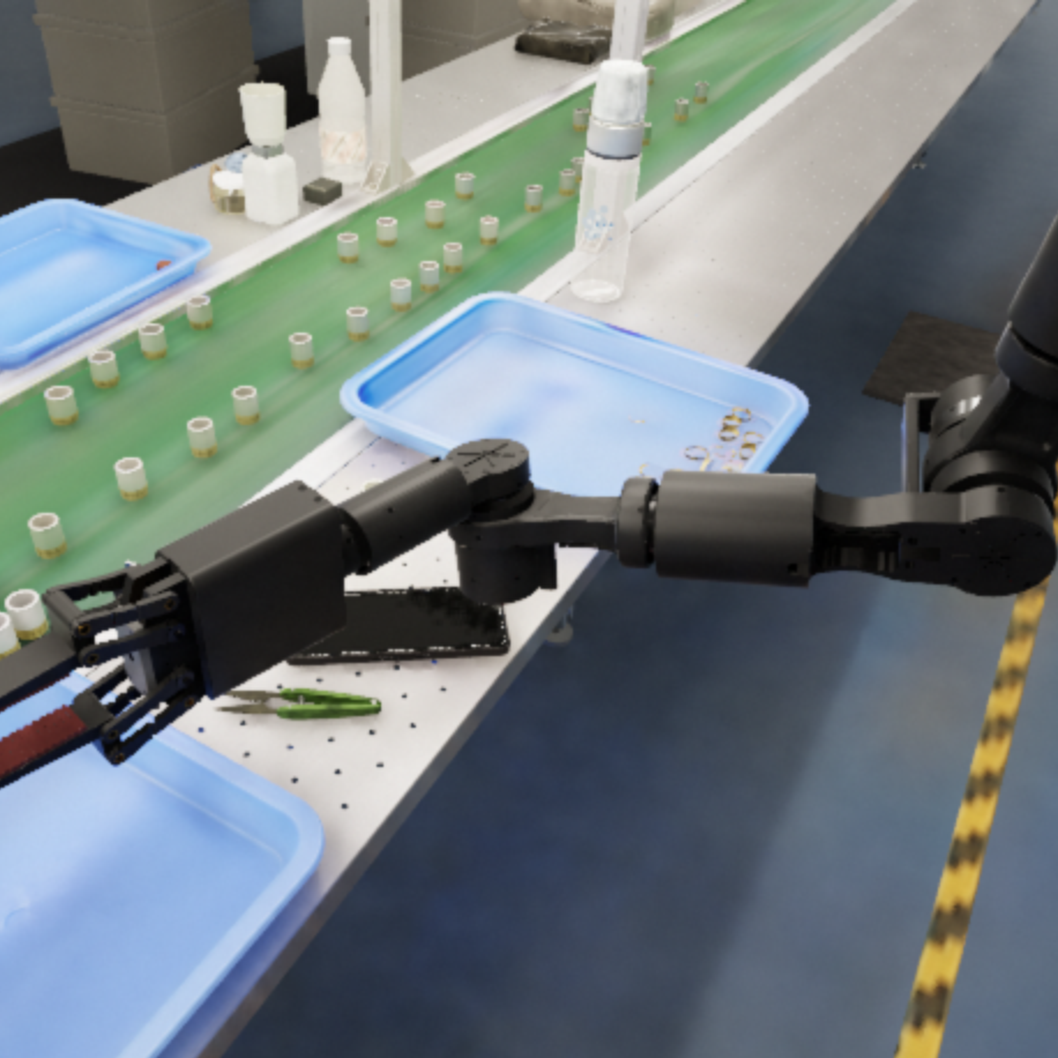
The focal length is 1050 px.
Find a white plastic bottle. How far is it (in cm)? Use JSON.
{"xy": [264, 197], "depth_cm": 134.3}
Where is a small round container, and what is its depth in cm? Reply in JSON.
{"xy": [227, 188], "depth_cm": 136.7}
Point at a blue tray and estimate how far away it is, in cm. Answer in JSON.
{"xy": [38, 289], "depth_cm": 119.4}
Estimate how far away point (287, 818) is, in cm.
62.8
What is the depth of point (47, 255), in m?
1.263
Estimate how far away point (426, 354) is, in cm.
108.0
